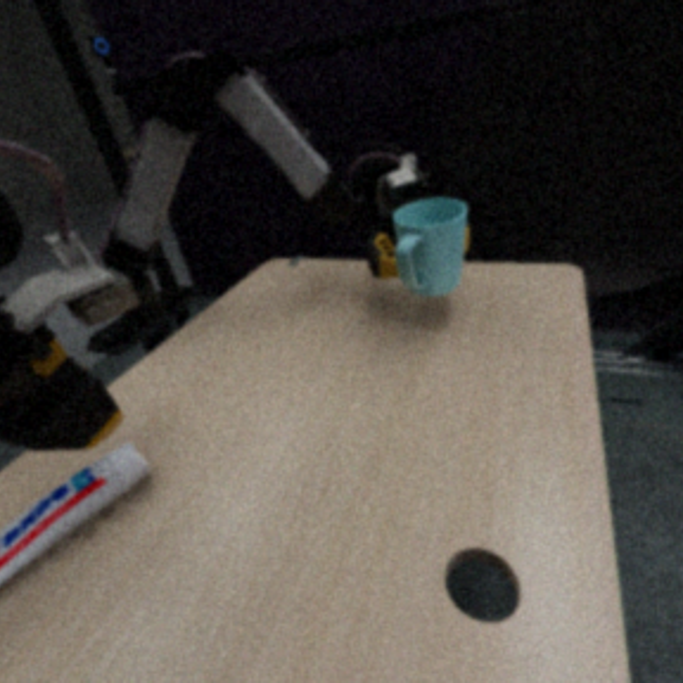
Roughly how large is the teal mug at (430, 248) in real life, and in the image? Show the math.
True span ≈ 13.0 cm
Endpoints: (430, 199), (430, 296)
Span in the image = 296 - 199 = 97 px
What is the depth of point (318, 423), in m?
0.451
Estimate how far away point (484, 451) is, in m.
0.384
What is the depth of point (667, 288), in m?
1.515
